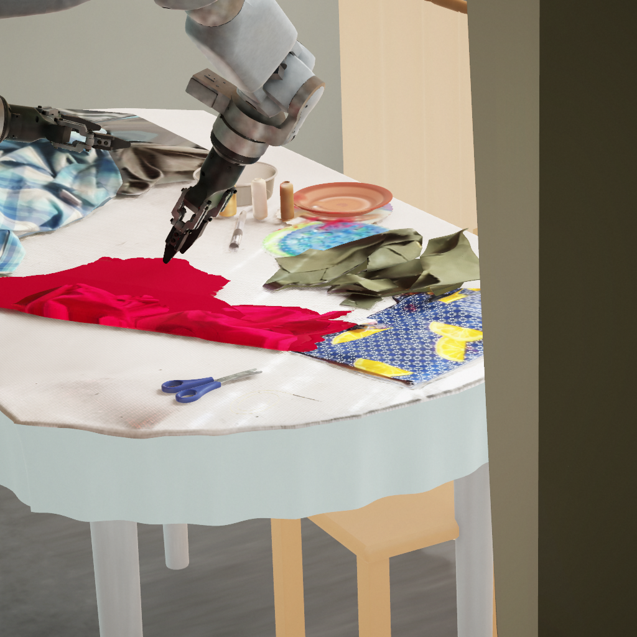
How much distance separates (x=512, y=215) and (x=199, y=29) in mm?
711

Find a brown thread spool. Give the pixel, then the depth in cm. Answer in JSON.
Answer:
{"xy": [288, 187], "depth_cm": 309.8}

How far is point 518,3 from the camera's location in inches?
74.48

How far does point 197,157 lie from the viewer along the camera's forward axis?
3.357 m

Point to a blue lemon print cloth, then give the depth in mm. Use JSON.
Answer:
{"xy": [451, 324], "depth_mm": 2689}

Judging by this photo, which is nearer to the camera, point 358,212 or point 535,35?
point 535,35

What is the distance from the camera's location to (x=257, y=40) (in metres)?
2.590

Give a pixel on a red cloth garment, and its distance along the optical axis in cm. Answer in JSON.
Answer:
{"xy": [190, 298], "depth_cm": 280.2}

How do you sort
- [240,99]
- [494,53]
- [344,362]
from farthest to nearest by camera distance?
1. [240,99]
2. [344,362]
3. [494,53]

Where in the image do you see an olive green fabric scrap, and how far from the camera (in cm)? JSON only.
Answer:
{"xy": [379, 258], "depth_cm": 287.8}

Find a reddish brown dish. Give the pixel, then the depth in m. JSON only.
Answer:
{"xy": [372, 197], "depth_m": 3.179}

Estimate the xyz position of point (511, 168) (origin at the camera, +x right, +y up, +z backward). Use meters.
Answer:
(0.168, 0.130, -1.937)

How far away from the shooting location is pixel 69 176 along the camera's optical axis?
320.4cm

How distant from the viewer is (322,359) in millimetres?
2621

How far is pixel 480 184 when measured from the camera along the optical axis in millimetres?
1923

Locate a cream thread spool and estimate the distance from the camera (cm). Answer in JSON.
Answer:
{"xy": [259, 208], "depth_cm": 311.9}

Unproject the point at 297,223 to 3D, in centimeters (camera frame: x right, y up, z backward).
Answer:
(-2.9, 13.3, -309.7)

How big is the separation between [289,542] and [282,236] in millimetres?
436

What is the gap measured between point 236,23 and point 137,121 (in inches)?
37.82

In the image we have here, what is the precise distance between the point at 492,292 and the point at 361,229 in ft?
3.649

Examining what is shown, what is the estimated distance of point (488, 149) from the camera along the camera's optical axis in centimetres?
191.7

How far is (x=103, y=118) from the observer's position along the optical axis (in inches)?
136.70

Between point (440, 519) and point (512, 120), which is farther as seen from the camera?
point (440, 519)
